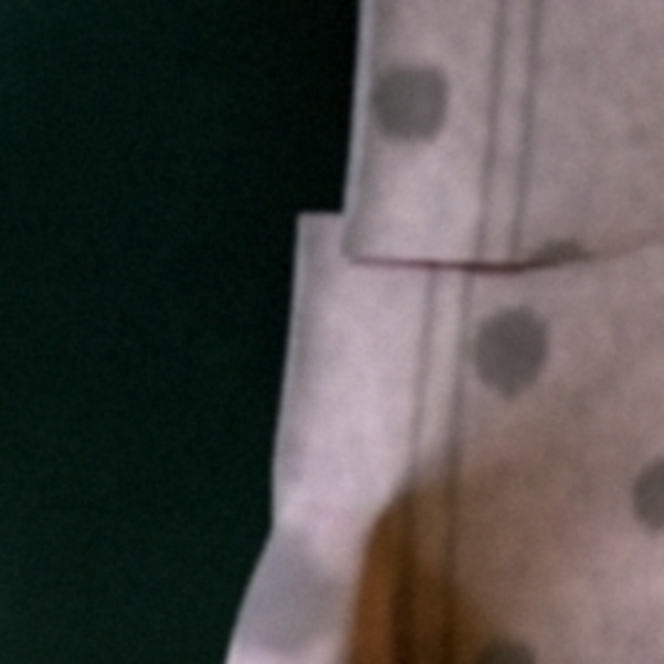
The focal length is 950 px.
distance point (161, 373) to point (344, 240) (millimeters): 284
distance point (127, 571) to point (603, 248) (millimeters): 317
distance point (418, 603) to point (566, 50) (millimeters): 61
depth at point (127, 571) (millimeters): 382
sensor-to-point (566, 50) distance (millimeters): 104
